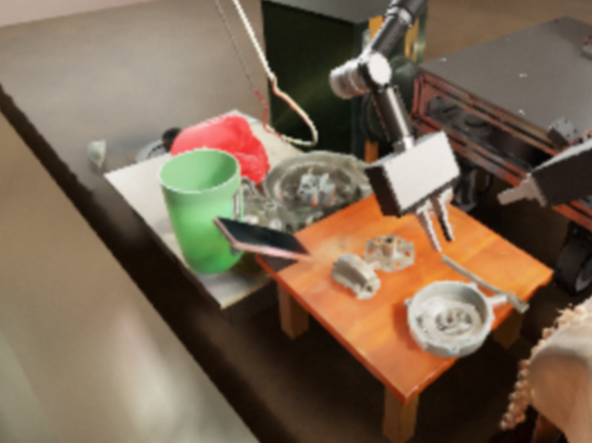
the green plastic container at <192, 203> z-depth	37 inches
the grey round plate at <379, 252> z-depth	38 inches
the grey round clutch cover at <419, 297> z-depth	33 inches
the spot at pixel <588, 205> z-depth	34 inches
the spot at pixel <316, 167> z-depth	48 inches
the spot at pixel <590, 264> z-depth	40 inches
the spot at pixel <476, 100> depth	38 inches
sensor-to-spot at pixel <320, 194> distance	44 inches
